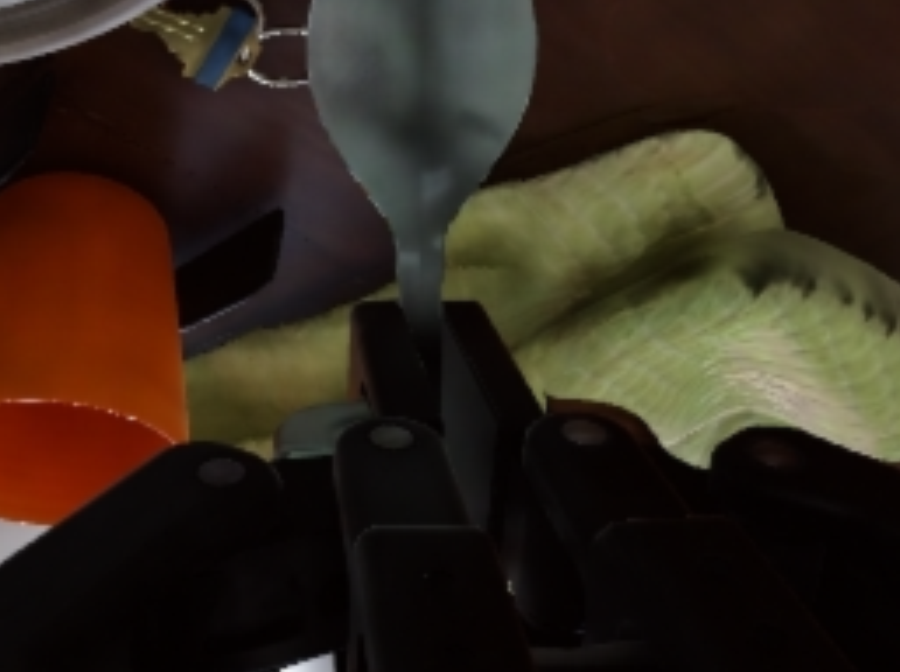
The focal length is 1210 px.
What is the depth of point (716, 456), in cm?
12.5
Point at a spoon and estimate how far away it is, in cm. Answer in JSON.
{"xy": [393, 61], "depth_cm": 16.3}
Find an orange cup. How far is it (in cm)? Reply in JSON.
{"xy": [85, 344], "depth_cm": 31.2}
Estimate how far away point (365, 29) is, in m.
0.159
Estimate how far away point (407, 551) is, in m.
0.101
